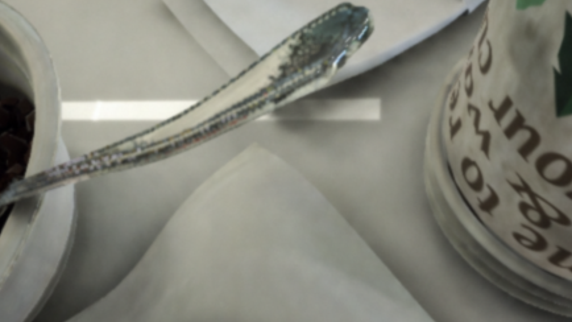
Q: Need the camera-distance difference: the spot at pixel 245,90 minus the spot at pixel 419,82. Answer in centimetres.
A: about -10.4 centimetres
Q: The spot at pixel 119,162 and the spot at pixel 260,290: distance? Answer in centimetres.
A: about 4.9 centimetres
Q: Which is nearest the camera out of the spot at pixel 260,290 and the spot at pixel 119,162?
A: the spot at pixel 119,162
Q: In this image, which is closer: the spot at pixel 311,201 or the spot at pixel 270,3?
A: the spot at pixel 311,201
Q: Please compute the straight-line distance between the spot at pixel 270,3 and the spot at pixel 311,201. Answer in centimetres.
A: about 10.5 centimetres
